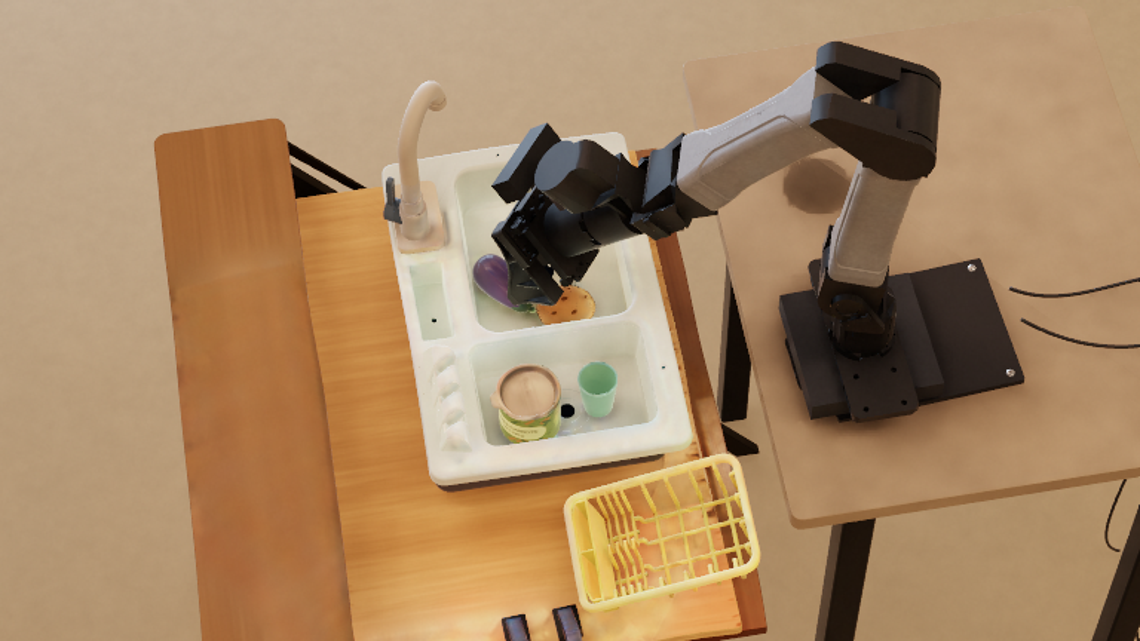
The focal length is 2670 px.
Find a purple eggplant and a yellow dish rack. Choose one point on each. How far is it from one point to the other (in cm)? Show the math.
Purple eggplant: at (495, 284), depth ~ 277.6 cm
Yellow dish rack: at (594, 570), depth ~ 264.8 cm
Difference in the image plane ~ 30.3 cm
Depth difference = 277.6 - 264.8 = 12.8 cm
Distance = sqrt(difference in the image plane**2 + depth difference**2) = sqrt(30.3**2 + 12.8**2) = 32.9 cm
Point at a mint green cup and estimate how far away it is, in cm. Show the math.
Position in the image: (601, 401)
Edges: (597, 362), (597, 416)
Span in pixels = 416 - 362 = 54 px
Real span ~ 5.7 cm
Distance = focal length * real span / span in pixels = 2670 * 5.7 / 54 = 281.8 cm
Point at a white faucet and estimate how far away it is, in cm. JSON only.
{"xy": [398, 212], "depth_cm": 274.7}
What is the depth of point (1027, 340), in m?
2.82
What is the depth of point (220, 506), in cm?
259.7
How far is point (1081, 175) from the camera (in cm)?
293.7
